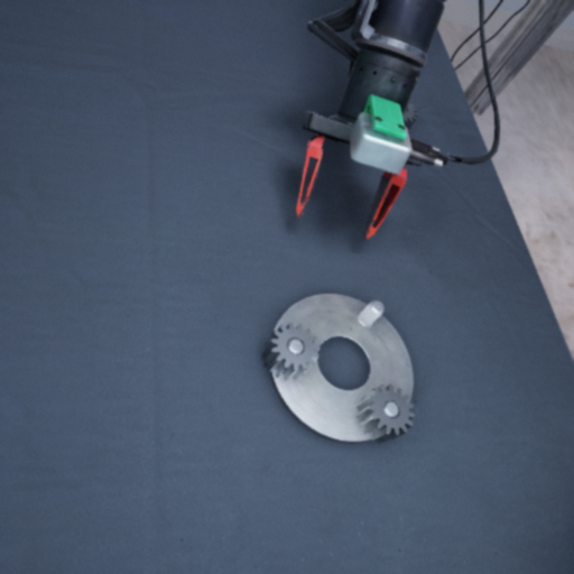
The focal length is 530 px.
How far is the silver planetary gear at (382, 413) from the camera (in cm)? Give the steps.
True size ≈ 4.4 cm
Endpoints: (358, 426), (406, 402)
Size in the image = √((406 - 358)² + (426 - 402)²) = 54 px
Depth = focal length × true size / size in the image = 530 × 4.4 / 54 = 43.2 cm
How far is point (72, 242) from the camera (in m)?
0.445
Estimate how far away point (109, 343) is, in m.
0.413
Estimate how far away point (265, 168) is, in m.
0.556
